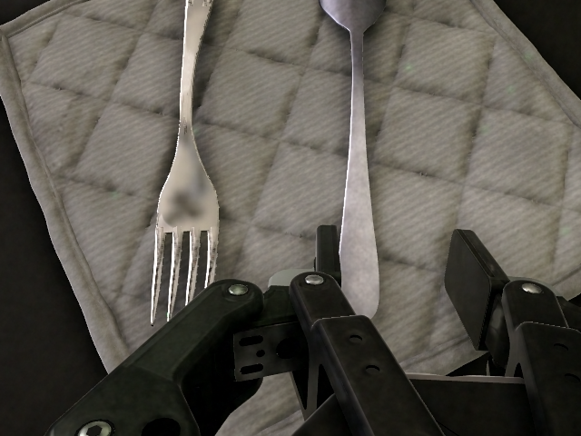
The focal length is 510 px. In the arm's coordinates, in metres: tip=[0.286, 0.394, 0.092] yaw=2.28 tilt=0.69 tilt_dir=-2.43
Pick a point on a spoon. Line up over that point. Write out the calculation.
Spoon: pixel (354, 242)
Going straight down, the gripper lands at: (382, 262)
Error right in the image ~ -0.010 m
Error up in the image ~ 0.006 m
Image right, in the arm's axes = (cos(yaw), sin(yaw)) = (cos(2.28), sin(2.28)) = (-0.651, 0.759)
Image up, in the arm's axes = (-sin(yaw), cos(yaw)) = (-0.759, -0.651)
Move = error right * image right + error up * image up = -0.010 * (-0.651, 0.759) + 0.006 * (-0.759, -0.651) = (0.002, -0.011) m
Target = tip + move = (0.286, 0.394) + (0.002, -0.011) = (0.288, 0.383) m
Length of the move = sqrt(0.002**2 + (-0.011)**2) = 0.011 m
Lined up already (within 0.02 m)? 0.011 < 0.02, so yes
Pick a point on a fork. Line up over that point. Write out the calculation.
Fork: pixel (184, 188)
Going straight down, the gripper lands at: (382, 262)
Error right in the image ~ -0.075 m
Error up in the image ~ 0.025 m
Image right, in the arm's axes = (cos(yaw), sin(yaw)) = (cos(2.28), sin(2.28)) = (-0.651, 0.759)
Image up, in the arm's axes = (-sin(yaw), cos(yaw)) = (-0.759, -0.651)
Move = error right * image right + error up * image up = -0.075 * (-0.651, 0.759) + 0.025 * (-0.759, -0.651) = (0.030, -0.073) m
Target = tip + move = (0.286, 0.394) + (0.030, -0.073) = (0.316, 0.321) m
Length of the move = sqrt(0.030**2 + (-0.073)**2) = 0.079 m
Lined up already (within 0.02 m)? 0.079 >= 0.02, so no
